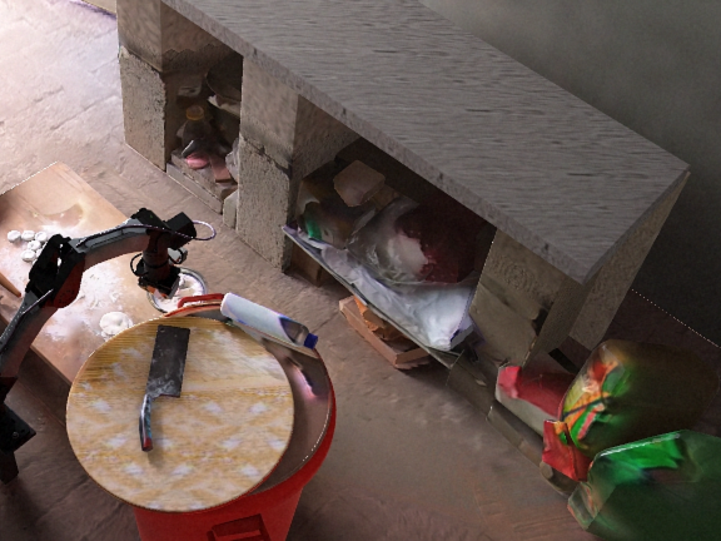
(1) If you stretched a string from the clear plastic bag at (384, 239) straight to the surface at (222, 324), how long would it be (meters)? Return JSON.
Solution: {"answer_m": 0.6}
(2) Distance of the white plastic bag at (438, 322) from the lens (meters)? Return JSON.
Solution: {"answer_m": 2.7}
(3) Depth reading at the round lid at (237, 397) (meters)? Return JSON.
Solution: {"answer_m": 2.1}
